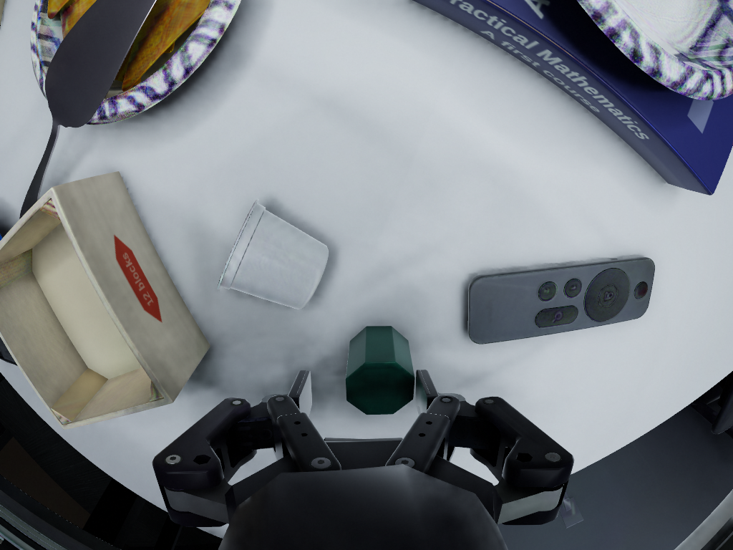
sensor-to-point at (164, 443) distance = 273 mm
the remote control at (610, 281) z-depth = 203 mm
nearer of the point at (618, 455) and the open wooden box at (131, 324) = the open wooden box at (131, 324)
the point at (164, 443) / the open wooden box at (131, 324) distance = 174 mm
